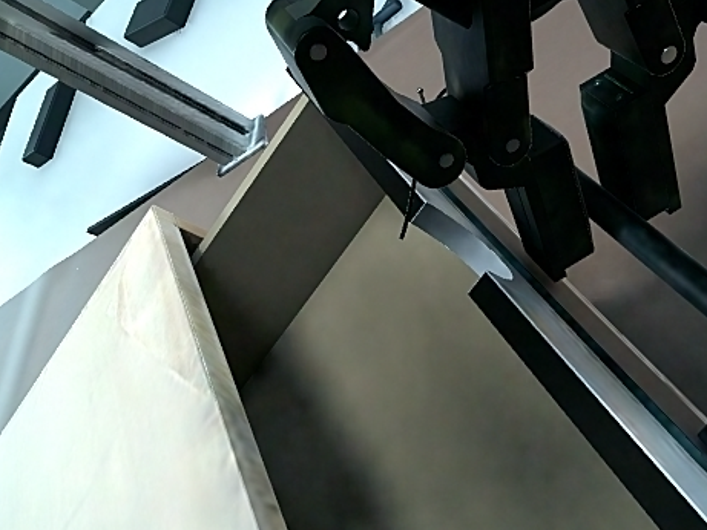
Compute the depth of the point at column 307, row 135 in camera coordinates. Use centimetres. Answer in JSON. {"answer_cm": 37.8}
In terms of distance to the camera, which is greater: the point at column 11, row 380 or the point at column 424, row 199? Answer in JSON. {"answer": "point at column 11, row 380"}
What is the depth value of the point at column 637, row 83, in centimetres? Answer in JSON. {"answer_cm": 23.6}
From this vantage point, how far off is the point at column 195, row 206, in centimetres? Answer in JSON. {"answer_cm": 88.0}
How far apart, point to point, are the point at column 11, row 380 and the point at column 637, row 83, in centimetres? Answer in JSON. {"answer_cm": 104.9}
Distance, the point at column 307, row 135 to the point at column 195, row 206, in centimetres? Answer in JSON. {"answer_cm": 52.3}
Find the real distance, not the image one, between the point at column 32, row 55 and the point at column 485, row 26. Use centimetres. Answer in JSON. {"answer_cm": 62.2}
